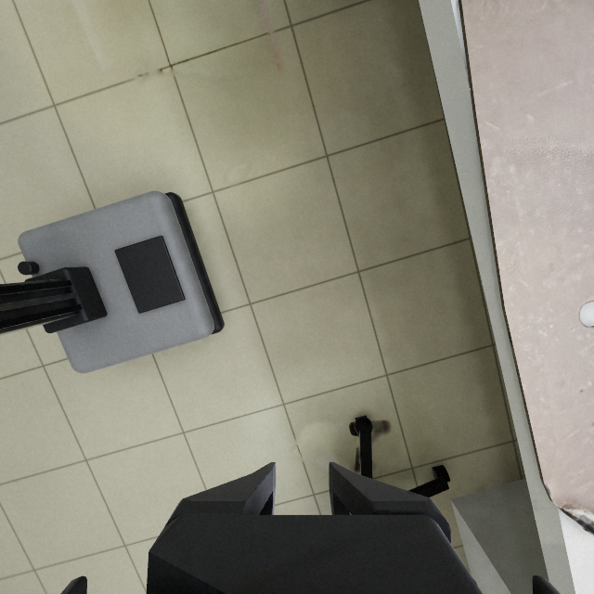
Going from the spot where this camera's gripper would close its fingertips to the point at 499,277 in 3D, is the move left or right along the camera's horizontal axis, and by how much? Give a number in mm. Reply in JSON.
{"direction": "right", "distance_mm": 150}

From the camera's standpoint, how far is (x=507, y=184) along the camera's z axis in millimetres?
197

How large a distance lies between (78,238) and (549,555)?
3.681 feet

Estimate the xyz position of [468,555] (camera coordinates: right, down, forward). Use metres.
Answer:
(0.714, 1.078, 1.141)

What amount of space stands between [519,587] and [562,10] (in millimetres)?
1341

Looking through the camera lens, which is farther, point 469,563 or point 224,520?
point 469,563

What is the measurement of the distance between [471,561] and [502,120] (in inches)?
64.68

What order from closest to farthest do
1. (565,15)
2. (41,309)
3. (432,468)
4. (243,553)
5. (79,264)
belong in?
(243,553) < (565,15) < (41,309) < (79,264) < (432,468)

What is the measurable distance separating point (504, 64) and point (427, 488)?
4.220 feet

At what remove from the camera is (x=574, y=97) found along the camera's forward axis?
18.9cm

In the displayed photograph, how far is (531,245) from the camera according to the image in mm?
203

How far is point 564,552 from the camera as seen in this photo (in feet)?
0.813

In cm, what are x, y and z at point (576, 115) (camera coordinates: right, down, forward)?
(19.5, -12.6, 19.0)

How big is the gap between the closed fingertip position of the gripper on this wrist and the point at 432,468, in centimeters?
127.3

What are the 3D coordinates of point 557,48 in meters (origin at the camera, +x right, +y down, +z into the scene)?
(0.176, -0.168, 0.184)

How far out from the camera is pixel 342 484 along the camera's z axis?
10.7cm

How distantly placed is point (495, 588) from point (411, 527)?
4.760 ft

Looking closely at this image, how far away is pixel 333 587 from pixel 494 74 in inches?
10.97

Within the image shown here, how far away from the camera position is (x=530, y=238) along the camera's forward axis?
20.2 centimetres

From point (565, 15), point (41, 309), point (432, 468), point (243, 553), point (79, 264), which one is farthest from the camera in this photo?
point (432, 468)

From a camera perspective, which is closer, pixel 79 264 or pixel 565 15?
pixel 565 15

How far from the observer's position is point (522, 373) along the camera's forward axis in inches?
8.52

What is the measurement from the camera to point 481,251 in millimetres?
233

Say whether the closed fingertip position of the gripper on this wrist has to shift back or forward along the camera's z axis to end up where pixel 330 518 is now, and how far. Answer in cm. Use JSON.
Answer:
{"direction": "back", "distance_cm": 7.4}

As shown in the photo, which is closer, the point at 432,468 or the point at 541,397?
the point at 541,397

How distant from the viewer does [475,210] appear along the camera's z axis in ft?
0.733

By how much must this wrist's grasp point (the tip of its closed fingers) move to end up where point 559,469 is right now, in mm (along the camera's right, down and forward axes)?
(216, 51, 85)
